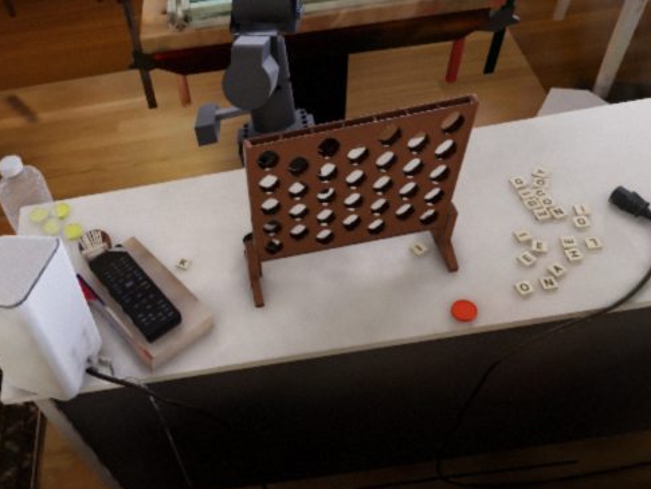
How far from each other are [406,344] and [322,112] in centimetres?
58.4

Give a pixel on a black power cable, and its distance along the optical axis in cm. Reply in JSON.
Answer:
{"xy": [638, 208], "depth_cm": 92.3}

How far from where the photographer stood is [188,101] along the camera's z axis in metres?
1.217

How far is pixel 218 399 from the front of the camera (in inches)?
33.32

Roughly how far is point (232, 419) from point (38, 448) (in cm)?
68.9

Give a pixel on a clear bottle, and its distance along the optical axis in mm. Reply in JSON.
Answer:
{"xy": [19, 190], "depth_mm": 722}

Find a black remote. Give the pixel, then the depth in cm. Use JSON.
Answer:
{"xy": [114, 270], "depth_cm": 78.9}

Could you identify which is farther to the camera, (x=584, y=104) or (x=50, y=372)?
(x=584, y=104)

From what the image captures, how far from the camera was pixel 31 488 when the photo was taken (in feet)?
4.025

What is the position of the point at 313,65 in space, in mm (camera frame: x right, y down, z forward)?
(-30, -324, 1159)

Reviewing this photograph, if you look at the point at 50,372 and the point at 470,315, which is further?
the point at 470,315

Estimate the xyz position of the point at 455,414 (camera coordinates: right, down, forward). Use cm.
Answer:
(20.9, 28.3, 104.7)

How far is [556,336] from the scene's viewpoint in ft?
2.919

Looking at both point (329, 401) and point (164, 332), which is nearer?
point (164, 332)

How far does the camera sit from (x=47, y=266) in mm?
594

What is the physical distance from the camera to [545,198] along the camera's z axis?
0.948 m

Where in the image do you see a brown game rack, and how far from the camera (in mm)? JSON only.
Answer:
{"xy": [412, 223], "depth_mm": 834}

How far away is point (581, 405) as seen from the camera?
111.0 cm

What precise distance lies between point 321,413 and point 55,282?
492mm

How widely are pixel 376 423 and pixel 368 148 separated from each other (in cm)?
51.0

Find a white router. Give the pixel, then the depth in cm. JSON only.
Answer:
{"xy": [30, 302], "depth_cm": 57.2}

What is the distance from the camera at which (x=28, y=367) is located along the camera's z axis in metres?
0.654
